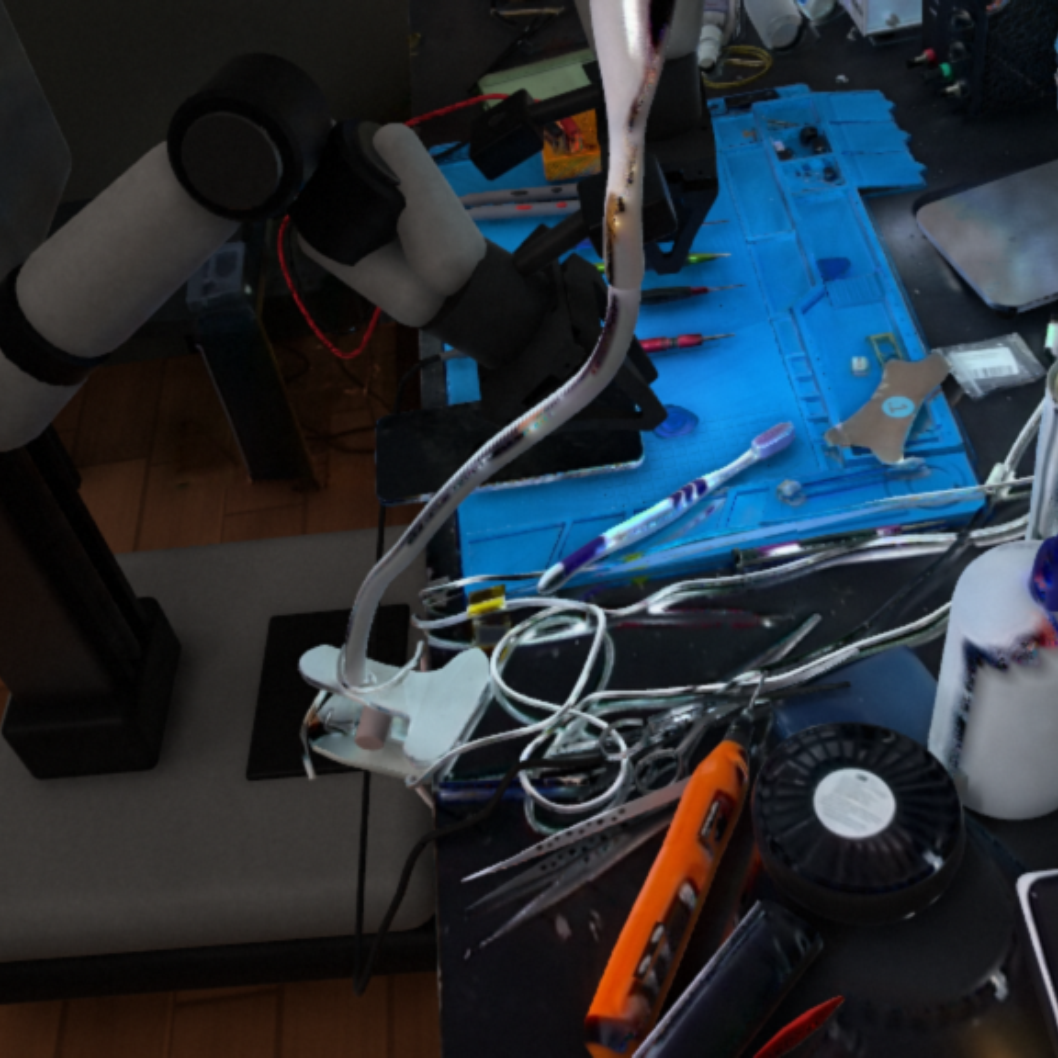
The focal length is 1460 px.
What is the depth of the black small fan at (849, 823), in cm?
65.0
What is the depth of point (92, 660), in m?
1.345
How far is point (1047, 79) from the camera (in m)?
1.053
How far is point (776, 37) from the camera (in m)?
1.132
